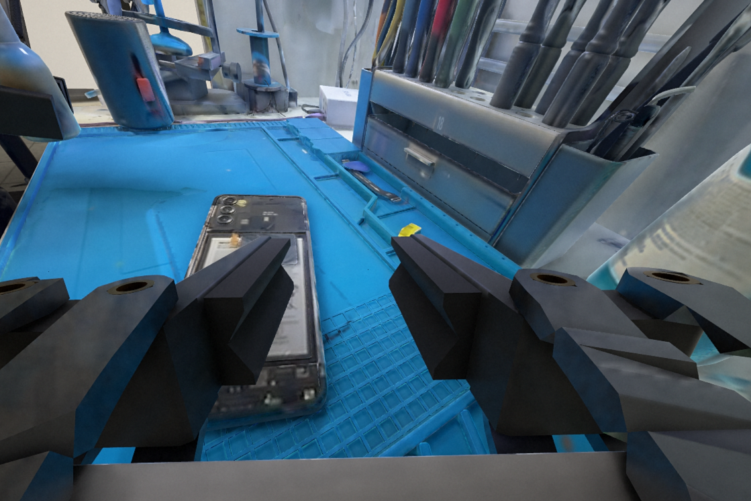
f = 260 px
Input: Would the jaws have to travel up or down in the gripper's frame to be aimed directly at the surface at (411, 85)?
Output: up
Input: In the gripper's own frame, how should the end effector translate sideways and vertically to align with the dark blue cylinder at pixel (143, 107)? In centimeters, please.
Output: left 21.4 centimeters and up 10.7 centimeters
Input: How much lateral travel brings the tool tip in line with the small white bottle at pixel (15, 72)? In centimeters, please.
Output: left 18.3 centimeters
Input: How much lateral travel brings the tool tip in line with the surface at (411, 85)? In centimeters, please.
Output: right 6.6 centimeters
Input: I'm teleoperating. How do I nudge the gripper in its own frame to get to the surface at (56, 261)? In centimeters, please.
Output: left 16.9 centimeters, down 1.4 centimeters and forward 4.8 centimeters
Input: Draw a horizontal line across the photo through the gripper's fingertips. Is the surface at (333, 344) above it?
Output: no
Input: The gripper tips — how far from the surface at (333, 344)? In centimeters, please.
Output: 5.1 centimeters
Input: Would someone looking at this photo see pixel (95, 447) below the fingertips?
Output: yes
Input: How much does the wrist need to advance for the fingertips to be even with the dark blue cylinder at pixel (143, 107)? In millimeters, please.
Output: 226 millimeters
